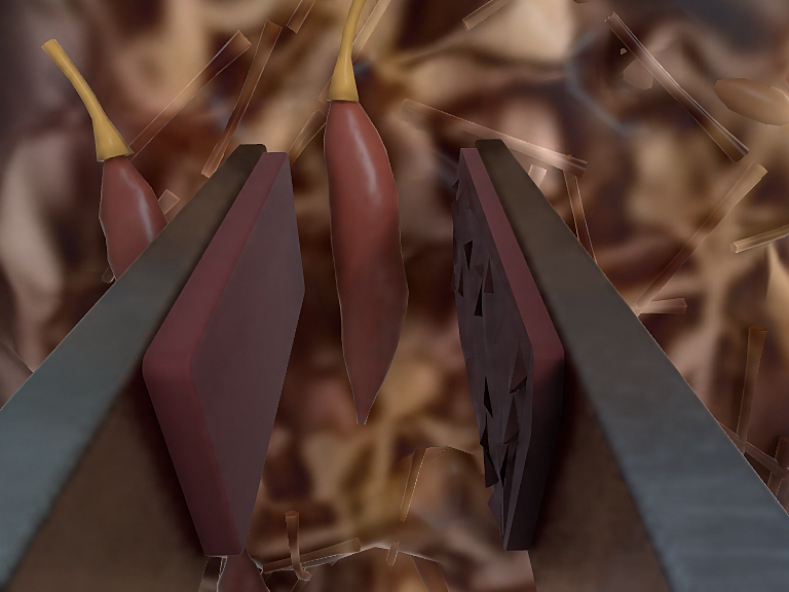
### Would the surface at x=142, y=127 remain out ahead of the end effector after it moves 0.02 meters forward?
nope

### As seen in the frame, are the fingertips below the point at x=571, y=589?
Nope.

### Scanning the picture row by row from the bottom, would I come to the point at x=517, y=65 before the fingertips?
Nope.

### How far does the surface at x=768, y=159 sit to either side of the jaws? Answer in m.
Roughly 0.06 meters to the right for the surface at x=768, y=159.

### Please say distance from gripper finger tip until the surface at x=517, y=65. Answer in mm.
29 millimeters, roughly.

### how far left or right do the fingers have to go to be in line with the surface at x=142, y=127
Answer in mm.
About 32 millimeters to the left.

